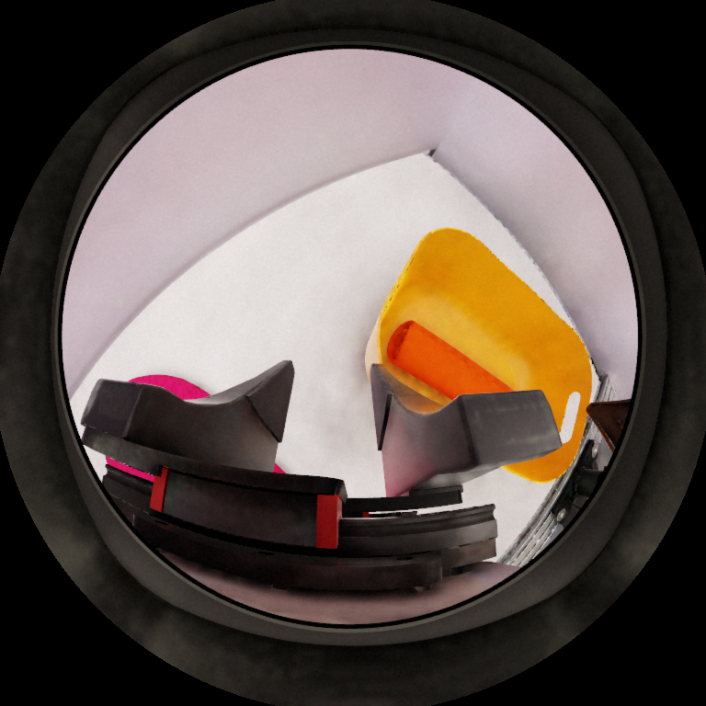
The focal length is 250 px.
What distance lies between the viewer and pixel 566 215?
12.93 inches

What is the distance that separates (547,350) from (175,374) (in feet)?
1.753

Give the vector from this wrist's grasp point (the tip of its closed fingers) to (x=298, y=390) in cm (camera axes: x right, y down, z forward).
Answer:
(-5.3, 4.2, 14.7)

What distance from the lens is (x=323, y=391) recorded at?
29.9 cm

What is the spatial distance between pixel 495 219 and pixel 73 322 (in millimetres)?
745

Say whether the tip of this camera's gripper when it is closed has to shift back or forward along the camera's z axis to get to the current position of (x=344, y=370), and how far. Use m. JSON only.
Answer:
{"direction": "forward", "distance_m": 0.161}

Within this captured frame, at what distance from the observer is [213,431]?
64mm

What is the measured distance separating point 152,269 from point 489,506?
0.373 metres

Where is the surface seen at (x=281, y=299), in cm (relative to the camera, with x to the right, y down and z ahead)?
(-9.3, -7.0, 31.1)

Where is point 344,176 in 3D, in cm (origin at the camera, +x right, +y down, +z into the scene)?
(-1.6, -31.4, 36.5)

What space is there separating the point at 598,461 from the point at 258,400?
0.774 metres

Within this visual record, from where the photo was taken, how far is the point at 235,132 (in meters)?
0.166

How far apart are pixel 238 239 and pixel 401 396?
346 mm

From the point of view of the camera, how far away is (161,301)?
0.280 meters

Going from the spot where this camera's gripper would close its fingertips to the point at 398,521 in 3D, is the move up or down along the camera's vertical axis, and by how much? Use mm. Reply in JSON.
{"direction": "down", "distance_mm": 23}

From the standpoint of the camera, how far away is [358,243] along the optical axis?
34.6cm

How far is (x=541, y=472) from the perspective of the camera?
22.1 cm

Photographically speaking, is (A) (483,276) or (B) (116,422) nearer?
(B) (116,422)

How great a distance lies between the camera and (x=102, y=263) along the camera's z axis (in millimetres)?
160

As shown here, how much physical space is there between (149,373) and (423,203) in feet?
1.718

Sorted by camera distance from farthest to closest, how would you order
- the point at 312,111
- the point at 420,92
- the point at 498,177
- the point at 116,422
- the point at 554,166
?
the point at 498,177 → the point at 554,166 → the point at 420,92 → the point at 312,111 → the point at 116,422

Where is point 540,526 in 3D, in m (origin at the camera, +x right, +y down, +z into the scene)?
(0.386, 0.357, 0.320)

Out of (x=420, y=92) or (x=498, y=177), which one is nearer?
(x=420, y=92)

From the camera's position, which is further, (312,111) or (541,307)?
(541,307)

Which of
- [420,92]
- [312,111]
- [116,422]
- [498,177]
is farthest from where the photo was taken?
[498,177]

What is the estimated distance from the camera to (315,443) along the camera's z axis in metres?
0.285

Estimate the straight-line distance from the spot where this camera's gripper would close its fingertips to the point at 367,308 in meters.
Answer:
0.195
